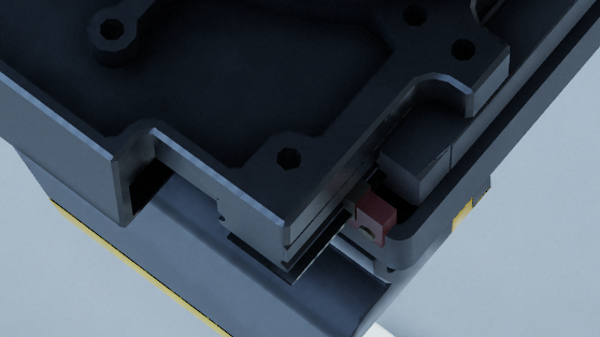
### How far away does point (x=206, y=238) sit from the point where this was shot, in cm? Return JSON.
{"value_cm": 39.5}

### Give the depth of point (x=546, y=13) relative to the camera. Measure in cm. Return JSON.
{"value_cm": 36.8}

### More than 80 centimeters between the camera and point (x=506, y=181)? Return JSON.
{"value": false}

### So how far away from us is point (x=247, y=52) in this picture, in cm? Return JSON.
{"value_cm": 36.3}

